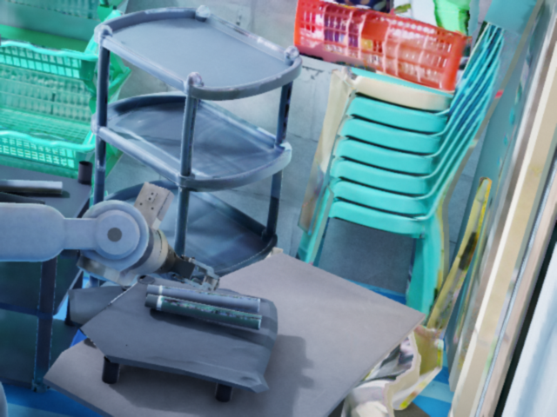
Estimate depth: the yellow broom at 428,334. It's 262 cm away.
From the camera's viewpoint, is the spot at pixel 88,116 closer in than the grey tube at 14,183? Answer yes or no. no
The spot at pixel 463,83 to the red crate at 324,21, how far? I'd say 34 cm.
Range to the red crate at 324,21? I'd estimate 243 cm.
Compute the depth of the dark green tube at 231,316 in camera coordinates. 191 cm.
